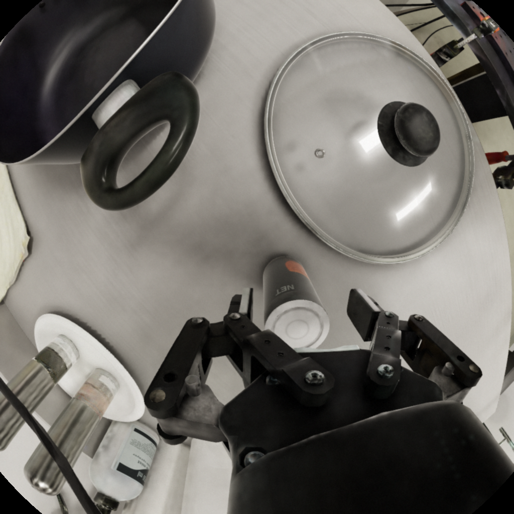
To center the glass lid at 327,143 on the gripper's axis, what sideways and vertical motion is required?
The alignment correction needed for the glass lid at 327,143 in the end effector's frame is 2.3 centimetres right and 11.5 centimetres up.
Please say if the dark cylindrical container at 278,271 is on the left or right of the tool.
Compared with the jaws, the dark cylindrical container at 278,271 is off to the left.
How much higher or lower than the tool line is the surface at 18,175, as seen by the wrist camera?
Seen from the wrist camera, the surface at 18,175 sits off the gripper axis vertically, at 13.3 centimetres up.
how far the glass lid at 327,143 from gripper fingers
The glass lid lies roughly 12.1 centimetres from the fingertips.
